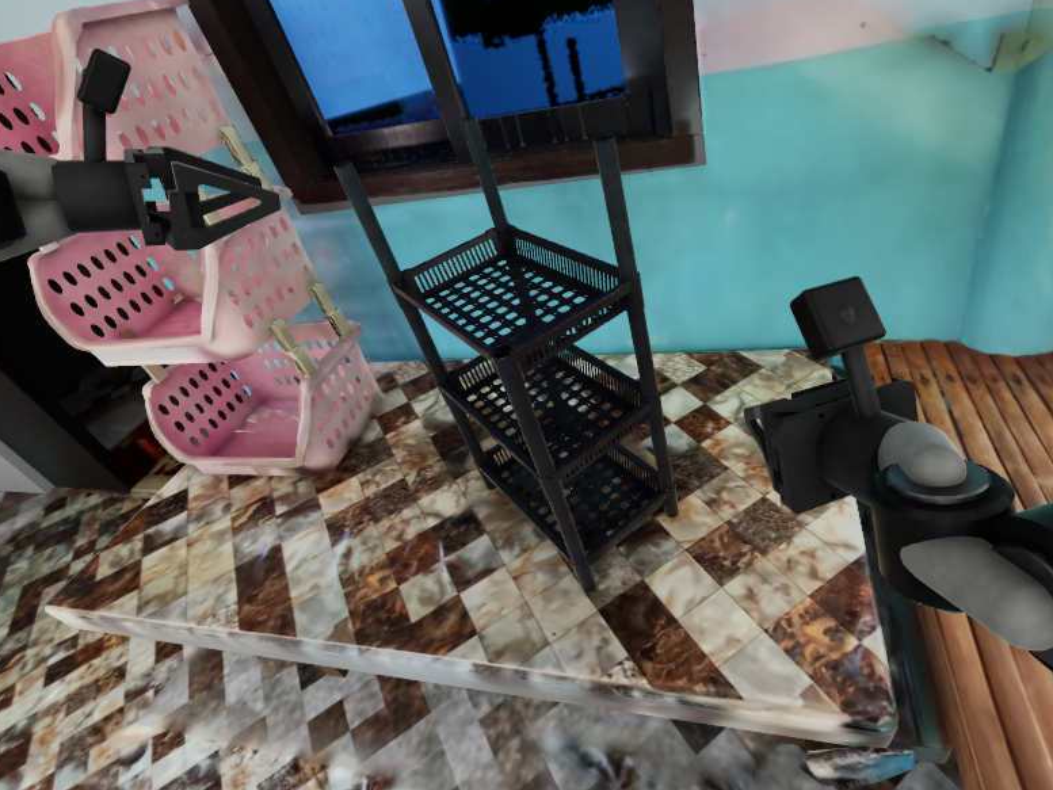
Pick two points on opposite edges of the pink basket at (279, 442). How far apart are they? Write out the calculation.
Physical size ≈ 36.4 cm
Opposite edges: (167, 451), (364, 357)
Apparent size = sqrt((364 - 167)^2 + (451 - 357)^2) = 218 px
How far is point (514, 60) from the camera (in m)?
0.803
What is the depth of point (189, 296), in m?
1.007
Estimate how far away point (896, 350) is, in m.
0.915
